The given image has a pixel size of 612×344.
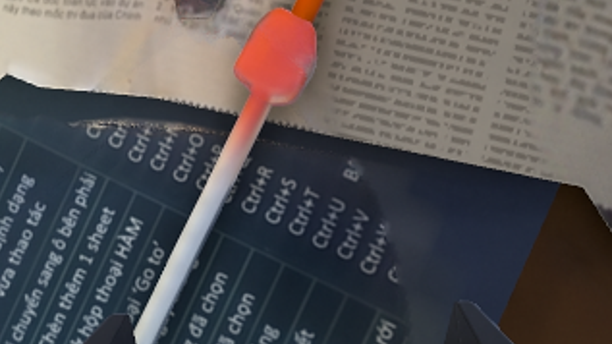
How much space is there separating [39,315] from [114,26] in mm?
108

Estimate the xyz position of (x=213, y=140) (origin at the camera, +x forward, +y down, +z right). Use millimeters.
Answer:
(227, -11, -33)

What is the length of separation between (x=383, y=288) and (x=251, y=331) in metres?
0.048

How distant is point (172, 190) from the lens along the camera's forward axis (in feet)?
0.742

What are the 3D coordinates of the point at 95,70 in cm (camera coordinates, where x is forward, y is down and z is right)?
(22.0, -3.5, -7.3)

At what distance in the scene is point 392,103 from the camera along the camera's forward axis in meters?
0.208

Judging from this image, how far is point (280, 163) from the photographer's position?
0.222m

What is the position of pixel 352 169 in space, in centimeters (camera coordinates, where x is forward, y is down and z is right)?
(21.9, -0.1, 1.6)

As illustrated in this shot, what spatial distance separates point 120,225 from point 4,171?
2.01 inches

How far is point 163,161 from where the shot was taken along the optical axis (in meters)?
0.228

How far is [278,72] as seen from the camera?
201mm

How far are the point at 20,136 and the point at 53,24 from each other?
45 millimetres

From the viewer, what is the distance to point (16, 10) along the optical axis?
0.742 feet

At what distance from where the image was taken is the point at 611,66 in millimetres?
206

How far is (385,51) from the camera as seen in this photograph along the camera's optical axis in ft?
0.688

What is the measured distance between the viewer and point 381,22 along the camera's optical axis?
21.1cm

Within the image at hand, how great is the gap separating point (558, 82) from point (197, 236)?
125 millimetres

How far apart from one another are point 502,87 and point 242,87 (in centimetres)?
8.5
